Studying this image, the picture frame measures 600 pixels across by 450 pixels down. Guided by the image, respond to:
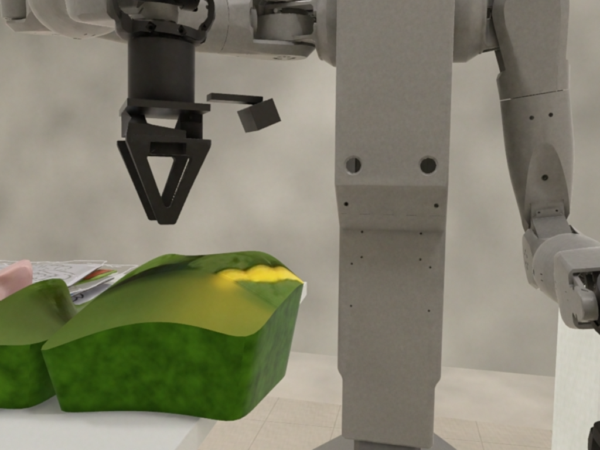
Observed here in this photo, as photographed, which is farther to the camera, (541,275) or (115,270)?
(541,275)

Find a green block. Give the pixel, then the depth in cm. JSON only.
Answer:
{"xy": [112, 352], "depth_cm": 29.3}

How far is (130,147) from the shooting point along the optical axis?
439 millimetres

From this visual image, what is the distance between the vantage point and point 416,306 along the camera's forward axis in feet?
3.172

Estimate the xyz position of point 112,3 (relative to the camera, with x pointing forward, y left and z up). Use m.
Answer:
(0.449, 0.152, 0.179)

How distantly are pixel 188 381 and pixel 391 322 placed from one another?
28.69 inches

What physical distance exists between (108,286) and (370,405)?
1.876 ft

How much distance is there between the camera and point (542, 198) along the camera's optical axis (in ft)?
3.224

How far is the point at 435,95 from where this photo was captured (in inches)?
34.37

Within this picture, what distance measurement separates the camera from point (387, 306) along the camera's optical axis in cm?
97.9

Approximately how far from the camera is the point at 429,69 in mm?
872

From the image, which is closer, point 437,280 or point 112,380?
point 112,380

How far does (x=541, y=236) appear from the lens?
946 millimetres

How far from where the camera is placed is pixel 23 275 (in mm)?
437

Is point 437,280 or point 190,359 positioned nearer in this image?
point 190,359

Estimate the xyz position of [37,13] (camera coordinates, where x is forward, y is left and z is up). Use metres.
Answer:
(0.666, 0.315, 0.254)

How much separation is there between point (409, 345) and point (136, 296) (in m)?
0.737

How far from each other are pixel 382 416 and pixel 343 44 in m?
0.649
